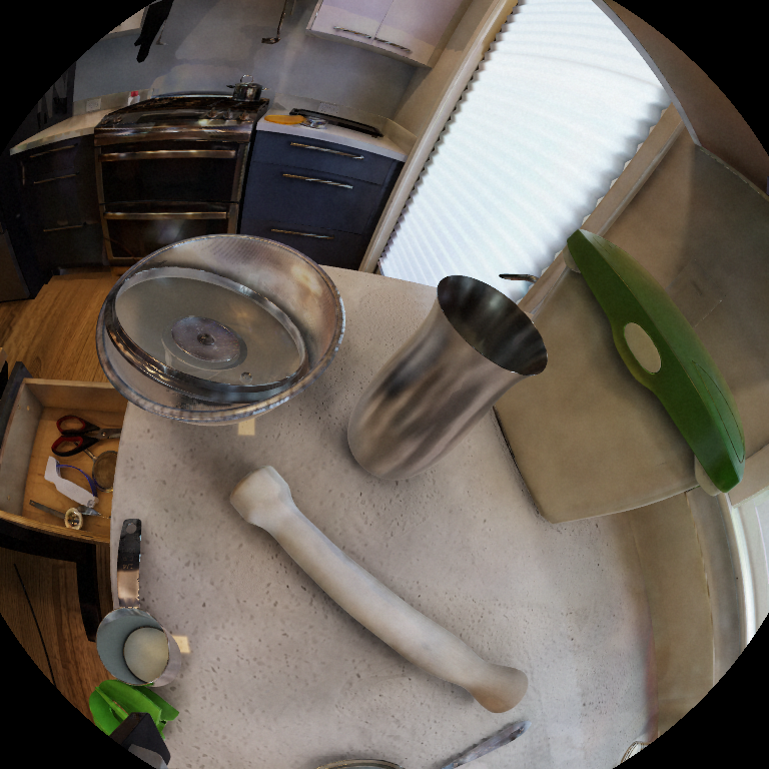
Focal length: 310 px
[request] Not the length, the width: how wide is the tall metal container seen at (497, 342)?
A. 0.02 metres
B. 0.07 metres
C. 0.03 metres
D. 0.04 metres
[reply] B
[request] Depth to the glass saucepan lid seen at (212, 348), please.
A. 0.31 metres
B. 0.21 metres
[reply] B
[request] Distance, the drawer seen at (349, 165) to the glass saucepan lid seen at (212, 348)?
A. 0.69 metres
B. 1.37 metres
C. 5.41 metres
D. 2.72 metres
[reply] B
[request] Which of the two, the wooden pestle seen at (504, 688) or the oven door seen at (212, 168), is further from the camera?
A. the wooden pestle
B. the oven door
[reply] B
